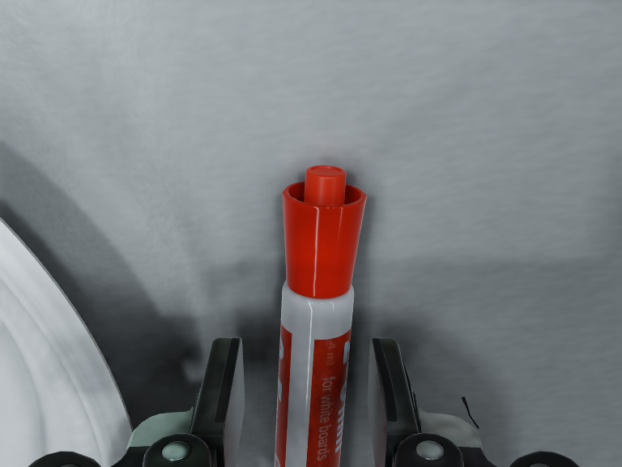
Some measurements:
The distance of point [315, 242] from the red marker near [308, 357] is about 3 cm.
The segment joining point [192, 443] and point [28, 446] has a length of 9 cm.
The camera is separated from the red marker near [308, 357] by 15 cm.
Point [28, 446] has a depth from the camera of 18 cm.
